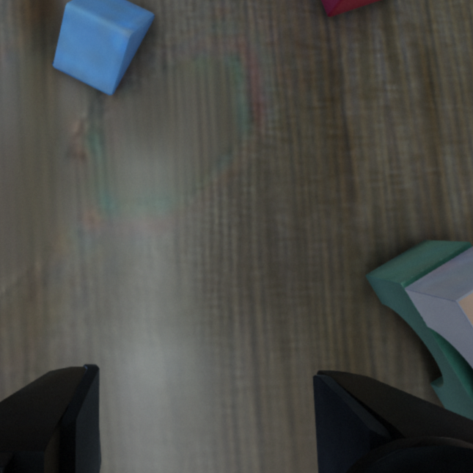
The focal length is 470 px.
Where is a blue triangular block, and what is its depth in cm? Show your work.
Location: (94, 19)
Endpoints: (62, 19), (134, 55)
Size in pixels = sqrt((134 - 62)^2 + (55 - 19)^2) = 80 px
True size ≈ 3.3 cm
Depth = focal length * true size / size in pixels = 470 * 3.3 / 80 = 19.4 cm
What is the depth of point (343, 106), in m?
0.204
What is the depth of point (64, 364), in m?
0.190
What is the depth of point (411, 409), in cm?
8.5
